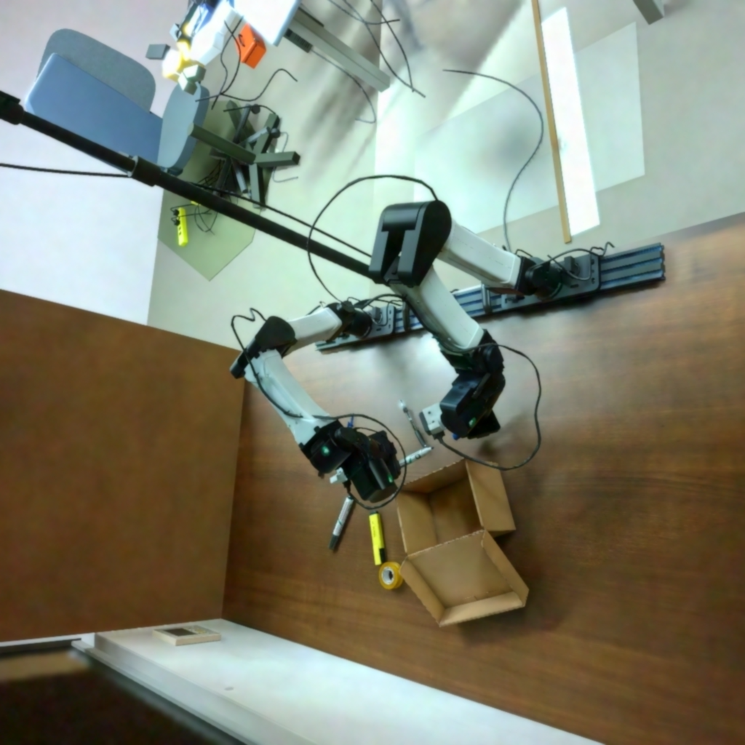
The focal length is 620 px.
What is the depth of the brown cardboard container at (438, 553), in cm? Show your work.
Actual size ≈ 27.7 cm
Opposite edges: (437, 469), (474, 619)
Apparent size = √((474 - 437)² + (619 - 469)²) = 154 px
Distance = focal length × actual size / apparent size = 620 × 27.7 / 154 = 111.5 cm
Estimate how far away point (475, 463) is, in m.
1.142
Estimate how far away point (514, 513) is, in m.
1.149
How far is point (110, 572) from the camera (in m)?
1.544
